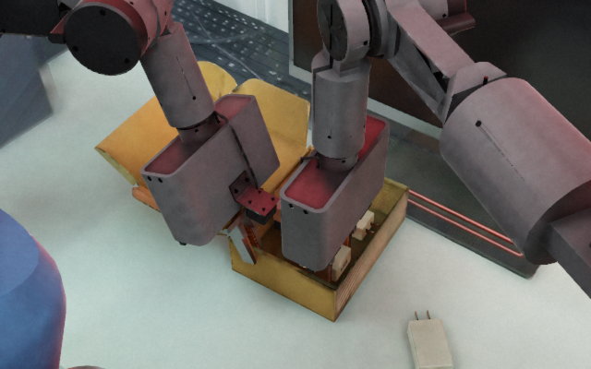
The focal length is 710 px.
what is distance between the white plug adapter at x=428, y=344 and the point at x=441, y=109
A rough figure will do.
about 31 centimeters
What is the Euclidean distance between the point at x=144, y=149 and the point at x=295, y=277? A rough figure will do.
about 24 centimeters
As seen in the photo, which lies farther from the camera: the point at x=162, y=179 or the point at x=441, y=109?
the point at x=162, y=179
Where along the depth axis is the white plug adapter at x=428, y=344, counting from the camera? A rough figure will do.
about 71 centimeters
Depth difference? the point at x=295, y=277 vs. the point at x=428, y=27. A rough figure will do.
about 24 centimeters
Distance of the point at x=440, y=355 relative to the point at x=428, y=27? A rough figure will do.
about 35 centimeters
